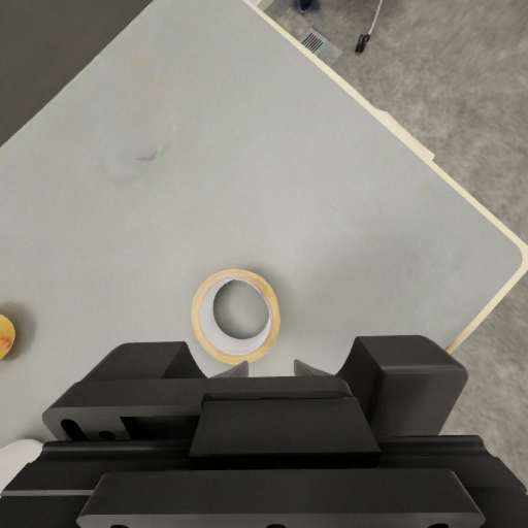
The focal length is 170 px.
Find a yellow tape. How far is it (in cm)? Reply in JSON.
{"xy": [242, 351], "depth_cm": 18.1}
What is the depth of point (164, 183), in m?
0.232
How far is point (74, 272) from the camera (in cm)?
22.8
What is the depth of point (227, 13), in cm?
24.4
